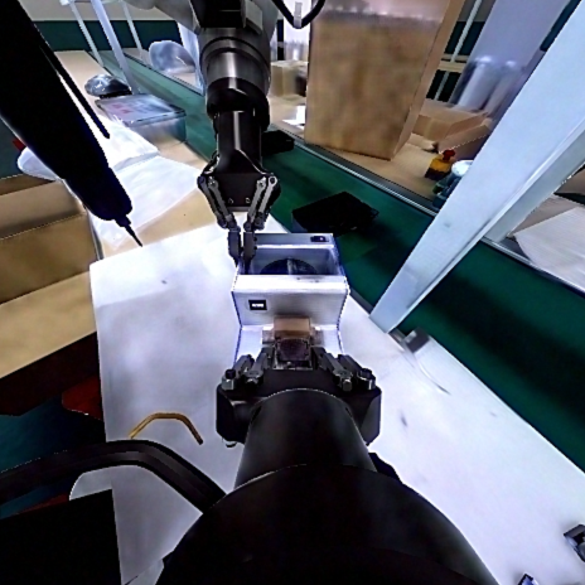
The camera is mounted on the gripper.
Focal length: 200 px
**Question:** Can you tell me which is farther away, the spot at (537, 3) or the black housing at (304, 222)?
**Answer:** The spot at (537, 3)

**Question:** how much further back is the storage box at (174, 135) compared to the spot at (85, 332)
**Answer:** 312mm

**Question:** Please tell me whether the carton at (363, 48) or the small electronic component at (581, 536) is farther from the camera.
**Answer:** The carton

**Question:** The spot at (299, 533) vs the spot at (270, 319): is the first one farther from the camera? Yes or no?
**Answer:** No

